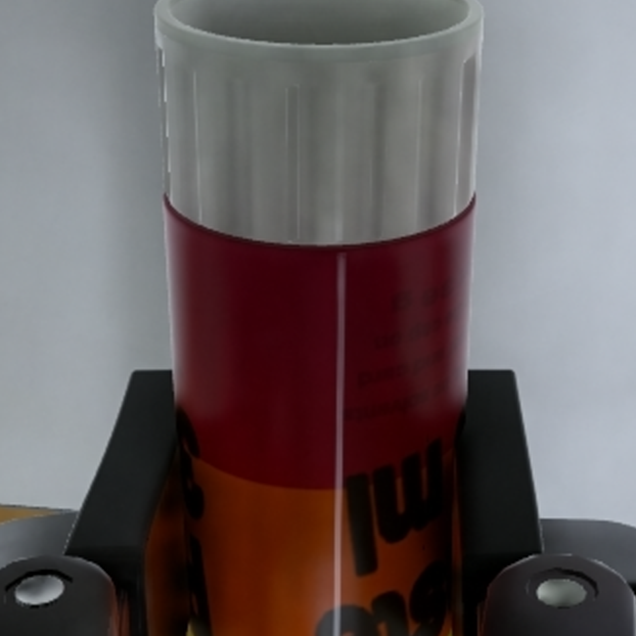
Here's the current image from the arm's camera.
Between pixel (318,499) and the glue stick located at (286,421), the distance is 0.9 centimetres.
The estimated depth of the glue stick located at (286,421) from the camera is 12.6 centimetres.
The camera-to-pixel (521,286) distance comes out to 20.5 centimetres.
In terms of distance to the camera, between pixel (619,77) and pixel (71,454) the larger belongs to pixel (71,454).
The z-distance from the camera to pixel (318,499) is 13.0 centimetres.
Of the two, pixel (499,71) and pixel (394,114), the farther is pixel (499,71).
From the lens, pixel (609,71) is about 19.1 centimetres away.
